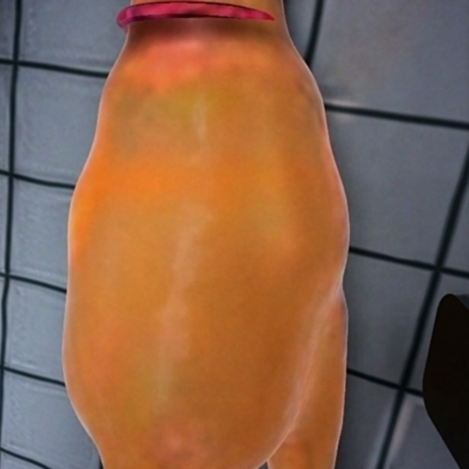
| hand-cam up/down offset from the tool axis to the orange rubber chicken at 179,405 (inches) | down: 1 |
| required lateral move for the spot at 398,228 | right |
